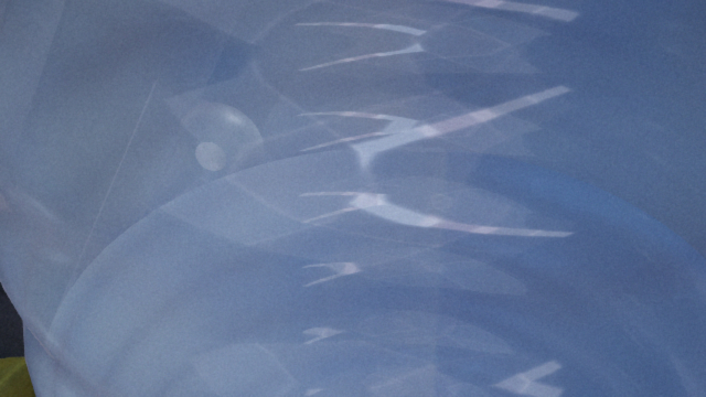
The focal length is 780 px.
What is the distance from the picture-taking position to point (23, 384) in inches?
3.41

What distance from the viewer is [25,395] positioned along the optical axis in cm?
8.7

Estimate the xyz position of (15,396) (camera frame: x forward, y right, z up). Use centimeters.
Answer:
(8.5, -3.7, -2.2)

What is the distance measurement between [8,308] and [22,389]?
6.4 centimetres

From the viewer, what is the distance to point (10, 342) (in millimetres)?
150

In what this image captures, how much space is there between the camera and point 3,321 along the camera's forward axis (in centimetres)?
14.7

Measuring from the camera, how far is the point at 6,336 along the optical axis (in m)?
0.149

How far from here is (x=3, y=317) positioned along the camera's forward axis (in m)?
0.146

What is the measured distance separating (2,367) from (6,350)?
0.073 metres

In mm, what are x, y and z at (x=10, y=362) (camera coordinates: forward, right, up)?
(87, -38, -18)

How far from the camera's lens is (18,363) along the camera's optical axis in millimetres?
87

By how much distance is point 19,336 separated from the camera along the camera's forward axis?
0.487ft

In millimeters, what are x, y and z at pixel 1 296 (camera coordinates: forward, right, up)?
(143, -64, -18)

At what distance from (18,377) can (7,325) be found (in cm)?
6.9

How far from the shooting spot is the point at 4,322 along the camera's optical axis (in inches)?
5.79
